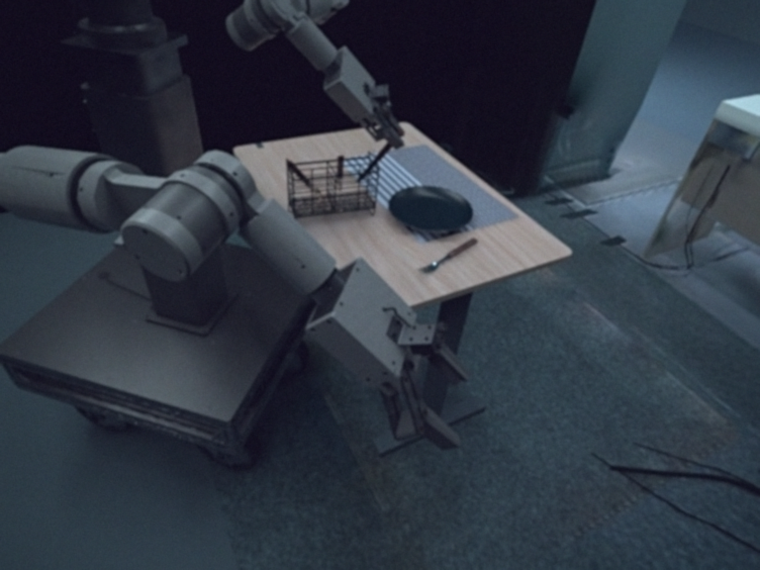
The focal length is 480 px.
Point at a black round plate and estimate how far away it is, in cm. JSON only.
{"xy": [448, 213], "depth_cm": 121.1}
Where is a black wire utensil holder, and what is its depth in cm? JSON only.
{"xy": [313, 178], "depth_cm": 106.0}
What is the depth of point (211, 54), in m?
2.121
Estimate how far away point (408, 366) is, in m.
0.486
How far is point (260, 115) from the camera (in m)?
2.393
